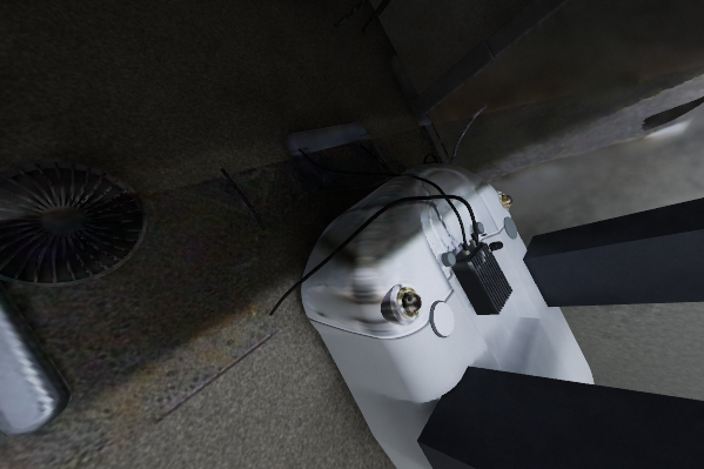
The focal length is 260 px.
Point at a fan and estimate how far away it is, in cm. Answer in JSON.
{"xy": [69, 246], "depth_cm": 42.8}
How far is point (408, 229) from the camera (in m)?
0.45
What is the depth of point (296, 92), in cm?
85.9
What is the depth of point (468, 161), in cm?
126.1
